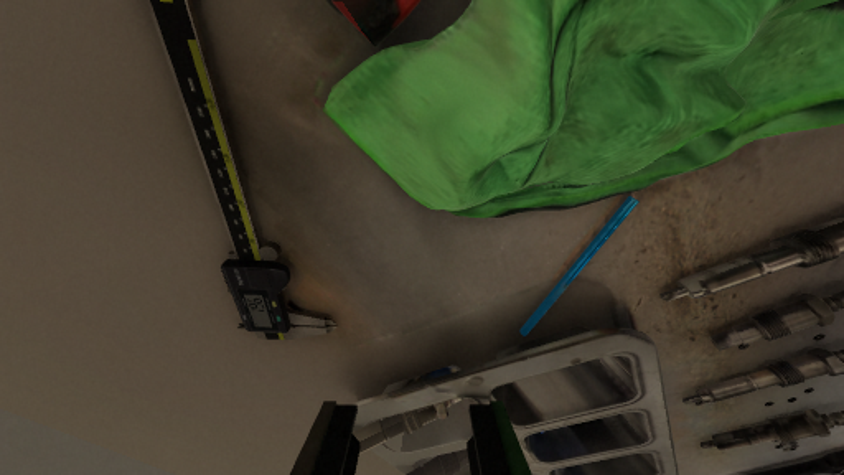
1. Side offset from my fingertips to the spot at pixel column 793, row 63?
Right by 6.2 inches
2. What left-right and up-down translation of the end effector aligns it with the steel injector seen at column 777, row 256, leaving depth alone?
Right by 8.5 inches; up by 1.4 inches
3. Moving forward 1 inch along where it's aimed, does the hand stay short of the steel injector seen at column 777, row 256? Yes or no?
Yes
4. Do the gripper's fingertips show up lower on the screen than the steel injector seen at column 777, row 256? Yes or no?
Yes
